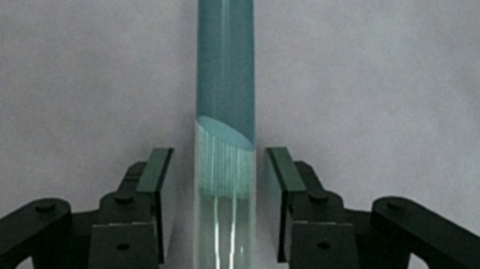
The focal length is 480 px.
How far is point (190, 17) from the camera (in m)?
0.179
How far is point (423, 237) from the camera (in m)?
0.090
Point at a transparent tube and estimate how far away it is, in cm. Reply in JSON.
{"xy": [225, 245], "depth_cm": 14.3}
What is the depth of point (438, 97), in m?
0.171
